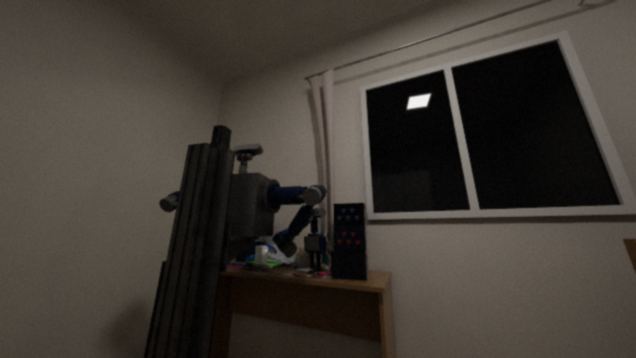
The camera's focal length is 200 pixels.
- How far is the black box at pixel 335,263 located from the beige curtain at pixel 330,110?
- 1040 mm
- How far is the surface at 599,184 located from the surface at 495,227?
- 454 mm
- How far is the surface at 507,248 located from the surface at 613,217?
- 419 mm
